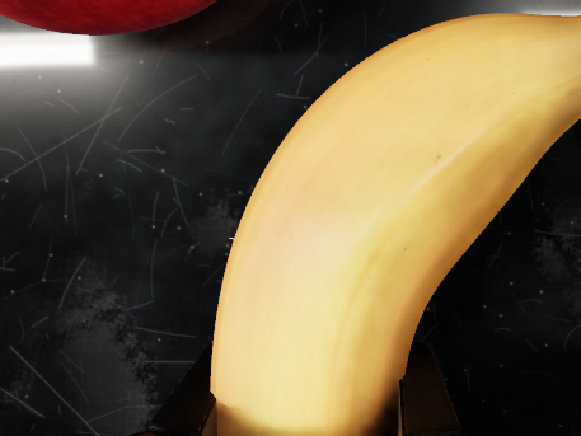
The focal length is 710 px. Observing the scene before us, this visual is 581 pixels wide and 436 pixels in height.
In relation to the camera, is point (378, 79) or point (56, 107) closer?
point (378, 79)

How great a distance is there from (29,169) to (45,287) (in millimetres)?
30

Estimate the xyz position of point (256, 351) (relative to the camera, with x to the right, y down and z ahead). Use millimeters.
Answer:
(-6, 24, 131)

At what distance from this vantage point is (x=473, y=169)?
12.3 centimetres

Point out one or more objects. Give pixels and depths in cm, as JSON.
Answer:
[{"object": "yellow banana", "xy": [378, 253], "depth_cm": 12.3}]

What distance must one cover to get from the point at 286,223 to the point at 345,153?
0.016 meters

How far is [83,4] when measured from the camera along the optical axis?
0.128 metres

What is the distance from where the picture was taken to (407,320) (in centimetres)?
13.6

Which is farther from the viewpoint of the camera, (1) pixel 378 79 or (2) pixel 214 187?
(2) pixel 214 187

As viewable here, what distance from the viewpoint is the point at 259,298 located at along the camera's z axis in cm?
13.0

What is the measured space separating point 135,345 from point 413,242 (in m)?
0.093

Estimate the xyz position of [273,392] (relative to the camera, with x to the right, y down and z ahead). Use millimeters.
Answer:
(-3, 32, 131)

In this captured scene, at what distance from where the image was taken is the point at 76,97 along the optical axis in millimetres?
180

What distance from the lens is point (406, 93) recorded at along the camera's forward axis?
4.88 inches

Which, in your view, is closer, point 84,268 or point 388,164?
point 388,164

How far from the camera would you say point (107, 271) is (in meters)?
0.186

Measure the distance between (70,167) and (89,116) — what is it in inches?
0.54

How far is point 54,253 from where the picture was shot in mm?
187
